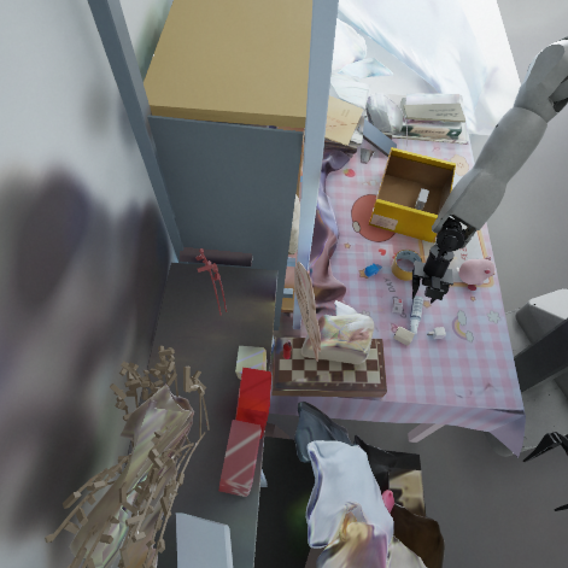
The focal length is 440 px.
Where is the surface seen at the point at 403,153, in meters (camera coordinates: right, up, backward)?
(0.387, 0.421, -1.424)

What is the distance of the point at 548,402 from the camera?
163.9 cm

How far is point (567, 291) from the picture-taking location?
68.85 inches

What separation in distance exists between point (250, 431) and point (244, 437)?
1.4 cm

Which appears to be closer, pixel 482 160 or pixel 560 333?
pixel 482 160

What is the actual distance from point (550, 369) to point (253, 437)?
121.2 centimetres

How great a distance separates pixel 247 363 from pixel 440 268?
59.4 centimetres

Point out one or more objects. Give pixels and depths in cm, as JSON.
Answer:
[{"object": "wooden chess box", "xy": [298, 374], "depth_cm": 112.3}, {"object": "blue-grey phone", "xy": [382, 142], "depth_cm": 155.5}]

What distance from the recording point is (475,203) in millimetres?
1032

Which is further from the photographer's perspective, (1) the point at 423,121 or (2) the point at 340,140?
(1) the point at 423,121

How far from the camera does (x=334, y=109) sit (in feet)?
5.098

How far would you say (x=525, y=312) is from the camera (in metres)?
1.744

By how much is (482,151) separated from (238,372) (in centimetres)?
76.9

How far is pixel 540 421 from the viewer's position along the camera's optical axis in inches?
63.13

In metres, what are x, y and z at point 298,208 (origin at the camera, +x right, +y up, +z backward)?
(0.031, 0.158, -0.920)

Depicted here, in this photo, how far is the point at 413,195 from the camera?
1.481m

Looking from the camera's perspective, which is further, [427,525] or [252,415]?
[427,525]

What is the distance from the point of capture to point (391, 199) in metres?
1.471
